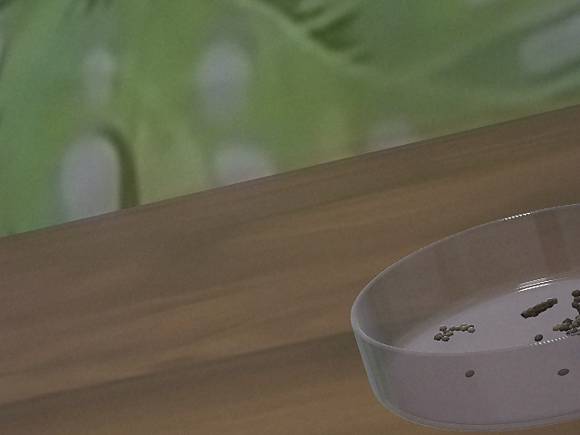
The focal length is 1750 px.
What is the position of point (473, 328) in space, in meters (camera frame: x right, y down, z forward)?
(0.045, 0.028, 0.434)

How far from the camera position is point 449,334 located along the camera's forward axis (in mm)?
435

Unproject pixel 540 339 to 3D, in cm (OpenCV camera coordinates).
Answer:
(5.9, 2.9, 41.5)

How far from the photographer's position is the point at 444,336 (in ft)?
1.42

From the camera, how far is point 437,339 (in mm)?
434

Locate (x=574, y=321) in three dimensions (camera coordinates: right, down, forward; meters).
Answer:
(0.066, 0.024, 0.409)

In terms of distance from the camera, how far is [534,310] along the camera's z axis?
0.42 meters

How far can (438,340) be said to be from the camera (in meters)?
0.43

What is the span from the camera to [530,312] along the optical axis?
41.7cm

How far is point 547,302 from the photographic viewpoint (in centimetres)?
41.7

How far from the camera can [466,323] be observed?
0.44m

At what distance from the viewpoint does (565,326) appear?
40.7 cm
